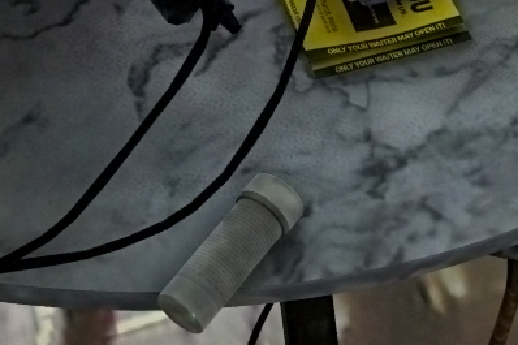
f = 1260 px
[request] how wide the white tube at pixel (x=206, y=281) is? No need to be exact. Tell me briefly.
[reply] Approximately 3 cm.
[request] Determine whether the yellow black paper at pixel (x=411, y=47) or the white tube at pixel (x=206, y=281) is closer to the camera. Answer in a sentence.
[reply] It's the white tube.
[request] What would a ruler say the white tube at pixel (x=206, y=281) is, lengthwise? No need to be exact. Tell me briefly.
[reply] Around 8 cm long.
